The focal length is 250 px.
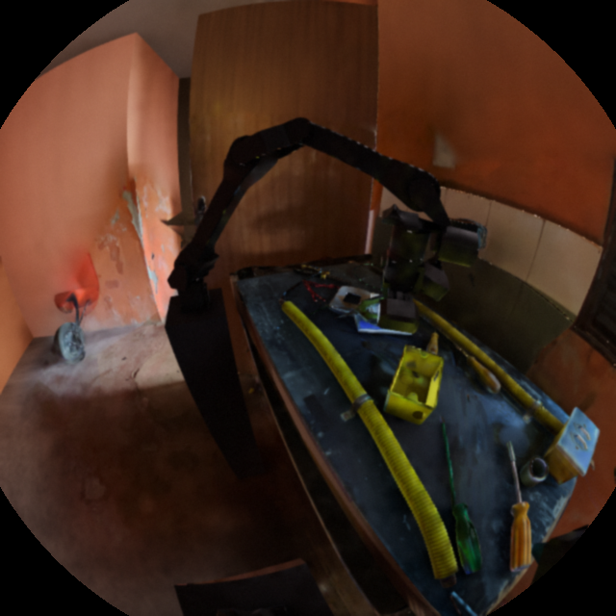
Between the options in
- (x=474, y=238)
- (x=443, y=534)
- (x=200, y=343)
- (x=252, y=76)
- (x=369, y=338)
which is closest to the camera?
(x=443, y=534)

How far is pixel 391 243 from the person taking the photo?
34.3cm

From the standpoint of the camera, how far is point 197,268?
0.435 meters

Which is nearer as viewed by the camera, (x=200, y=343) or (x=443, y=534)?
(x=443, y=534)

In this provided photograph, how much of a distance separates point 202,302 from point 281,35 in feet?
3.694

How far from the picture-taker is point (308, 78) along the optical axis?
26.77 inches

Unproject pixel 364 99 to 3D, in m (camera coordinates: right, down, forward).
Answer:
(0.227, -0.840, 0.721)

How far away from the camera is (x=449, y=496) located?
0.639 feet

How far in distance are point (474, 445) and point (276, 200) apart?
1036 millimetres

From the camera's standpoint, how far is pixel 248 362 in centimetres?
147.5

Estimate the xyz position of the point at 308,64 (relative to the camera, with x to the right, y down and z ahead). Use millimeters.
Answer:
(2, -980, 643)

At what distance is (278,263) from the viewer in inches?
44.34

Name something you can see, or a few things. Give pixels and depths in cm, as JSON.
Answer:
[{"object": "yellow junction box", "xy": [420, 397], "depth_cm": 32.8}, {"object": "orange nut driver", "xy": [509, 446], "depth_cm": 22.1}, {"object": "yellow conduit", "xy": [515, 388], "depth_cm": 29.8}, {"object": "green screwdriver", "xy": [466, 532], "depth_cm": 13.7}]

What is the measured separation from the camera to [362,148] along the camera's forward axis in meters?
0.271

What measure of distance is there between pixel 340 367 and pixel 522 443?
0.326 metres

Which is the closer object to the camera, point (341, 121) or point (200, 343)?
point (200, 343)

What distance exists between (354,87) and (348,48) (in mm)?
201

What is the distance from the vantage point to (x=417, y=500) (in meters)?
0.179
